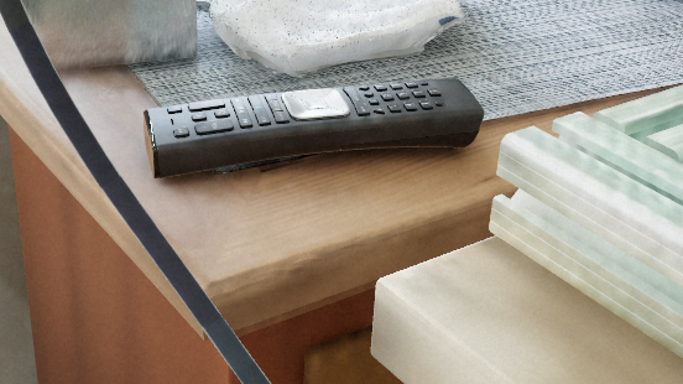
Pixel x=432, y=102 to the black remote at pixel x=274, y=130, how far (centimeters)? Tell me briefly. -> Roughly 9.5 cm.
What's the depth to the black remote at pixel x=274, y=130 (centimeters)? Tell me briefly. -> It's 59.3 cm away.
Next, the distance between pixel x=521, y=269 and pixel x=281, y=118. Report lengths in centimeters. Tell me briefly. -> About 26.3 cm, straight-line.
Estimate the camera's range to pixel x=281, y=118. Report lengths in centimeters. Tell me briefly. -> Depth: 59.9 cm.
Pixel x=141, y=74 is how far from the camera (centimeters)? Tell me briefly. -> Its depth is about 70.4 cm.
Pixel x=521, y=269 is how far from the camera (centimeters)? Tell me briefly. -> Its depth is about 36.1 cm.
